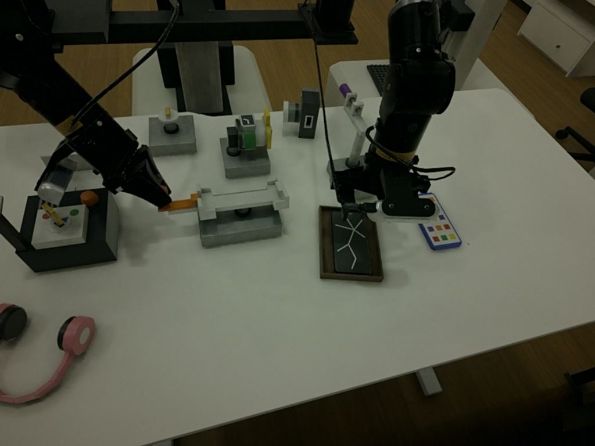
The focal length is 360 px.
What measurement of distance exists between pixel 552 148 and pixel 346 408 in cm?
91.8

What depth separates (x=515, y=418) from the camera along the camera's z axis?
1162mm

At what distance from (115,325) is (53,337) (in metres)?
0.075

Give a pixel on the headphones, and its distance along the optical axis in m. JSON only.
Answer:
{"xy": [81, 329], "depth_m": 0.442}

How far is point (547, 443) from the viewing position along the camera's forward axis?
112.8 cm

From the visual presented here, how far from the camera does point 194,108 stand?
1.181m

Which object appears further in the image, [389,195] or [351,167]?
[351,167]

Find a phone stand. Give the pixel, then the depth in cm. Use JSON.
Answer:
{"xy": [221, 217], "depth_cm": 57.7}

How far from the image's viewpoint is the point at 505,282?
0.591 m

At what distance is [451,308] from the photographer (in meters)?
0.553

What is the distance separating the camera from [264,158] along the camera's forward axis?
2.184 feet

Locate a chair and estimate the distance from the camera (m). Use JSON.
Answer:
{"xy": [591, 147], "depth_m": 1.875}

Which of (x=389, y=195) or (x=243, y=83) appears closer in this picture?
(x=389, y=195)

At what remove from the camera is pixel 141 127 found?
0.721 meters

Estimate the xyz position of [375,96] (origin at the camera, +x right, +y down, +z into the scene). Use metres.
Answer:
(0.313, -0.509, 1.445)

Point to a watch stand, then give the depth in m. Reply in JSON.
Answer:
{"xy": [235, 153], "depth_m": 0.659}

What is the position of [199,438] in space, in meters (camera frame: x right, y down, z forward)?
(-0.283, 0.623, 1.043)

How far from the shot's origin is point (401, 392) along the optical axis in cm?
117.4

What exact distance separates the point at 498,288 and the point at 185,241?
0.510 m

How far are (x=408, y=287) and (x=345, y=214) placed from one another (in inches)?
6.01

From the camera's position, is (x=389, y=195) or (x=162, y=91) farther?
(x=162, y=91)
